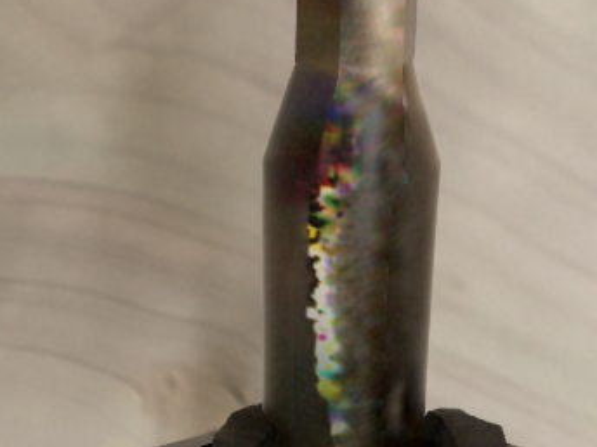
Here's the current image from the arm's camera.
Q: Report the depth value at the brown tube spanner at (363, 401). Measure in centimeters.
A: 9.4 cm.
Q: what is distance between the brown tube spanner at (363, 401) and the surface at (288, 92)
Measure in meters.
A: 0.036 m.
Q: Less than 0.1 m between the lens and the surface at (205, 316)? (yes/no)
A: No.
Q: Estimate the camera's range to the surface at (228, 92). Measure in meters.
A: 0.172 m.
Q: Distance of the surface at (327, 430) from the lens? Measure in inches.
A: 3.8 in.
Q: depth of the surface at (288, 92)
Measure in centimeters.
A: 8.8 cm.
